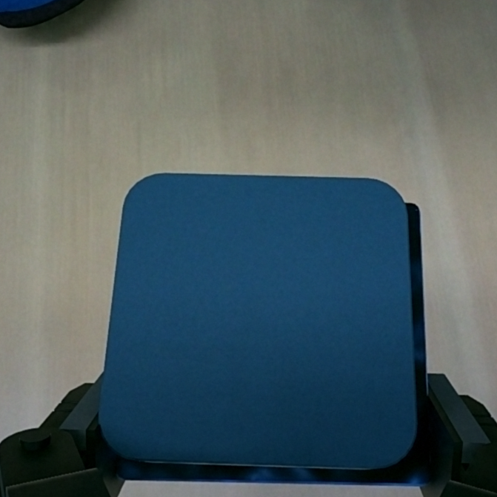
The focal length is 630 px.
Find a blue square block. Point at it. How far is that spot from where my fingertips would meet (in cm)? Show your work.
Where the fingertips would meet: pixel (274, 407), depth ≈ 15.1 cm
Blue square block: pixel (244, 341), depth ≈ 12.1 cm
Forward = object depth - fingertip depth = 12.1 - 15.1 = -3.0 cm
Right of the fingertips ≈ -0.6 cm
Down from the fingertips ≈ -2.0 cm
Total distance = sqrt(forward^2 + right^2 + down^2) = sqrt((-3.0)^2 + (-0.6)^2 + (-2.0)^2) = 3.7 cm
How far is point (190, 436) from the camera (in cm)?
11.5
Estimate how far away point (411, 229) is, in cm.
14.4
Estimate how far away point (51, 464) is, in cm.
10.0
